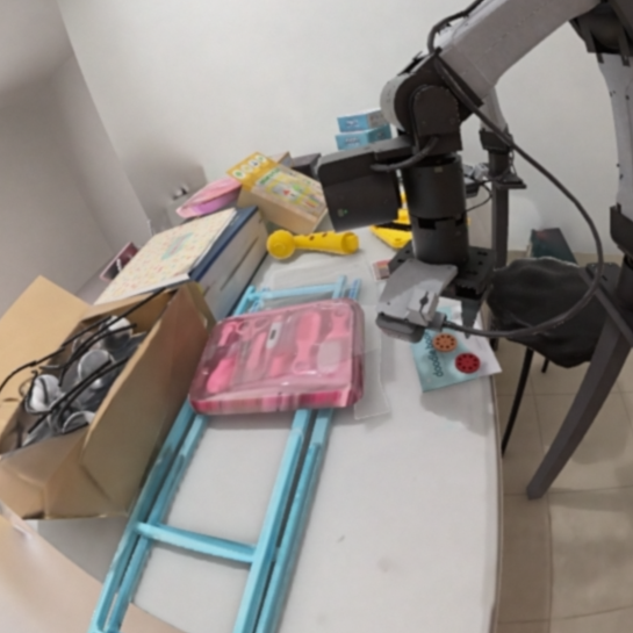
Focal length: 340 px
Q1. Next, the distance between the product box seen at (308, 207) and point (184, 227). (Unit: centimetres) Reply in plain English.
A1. 28.6 cm

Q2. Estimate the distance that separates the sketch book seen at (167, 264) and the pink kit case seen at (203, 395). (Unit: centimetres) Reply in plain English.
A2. About 29.1 cm apart.

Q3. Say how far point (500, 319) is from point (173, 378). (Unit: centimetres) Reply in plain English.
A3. 67.7 cm or so.

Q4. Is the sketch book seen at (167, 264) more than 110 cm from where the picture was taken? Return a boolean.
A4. False

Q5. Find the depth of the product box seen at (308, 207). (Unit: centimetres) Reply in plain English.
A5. Roughly 72.5 cm.

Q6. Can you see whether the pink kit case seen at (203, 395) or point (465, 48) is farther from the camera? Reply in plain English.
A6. The more distant is the pink kit case seen at (203, 395).

